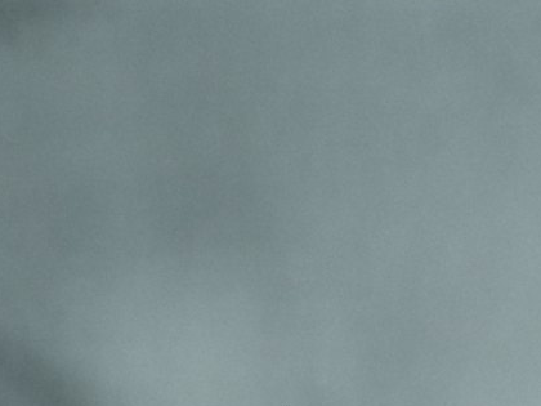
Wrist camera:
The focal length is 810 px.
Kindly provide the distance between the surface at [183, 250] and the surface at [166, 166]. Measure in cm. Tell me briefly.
Close to 1.0 centimeters.
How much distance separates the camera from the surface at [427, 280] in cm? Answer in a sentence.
That's 8.7 centimeters.
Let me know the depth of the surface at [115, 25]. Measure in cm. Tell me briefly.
Estimated at 7.6 centimeters.
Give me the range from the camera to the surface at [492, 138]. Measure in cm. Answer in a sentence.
Its depth is about 8.1 centimeters.
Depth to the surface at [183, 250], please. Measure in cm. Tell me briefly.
About 8.6 centimeters from the camera.
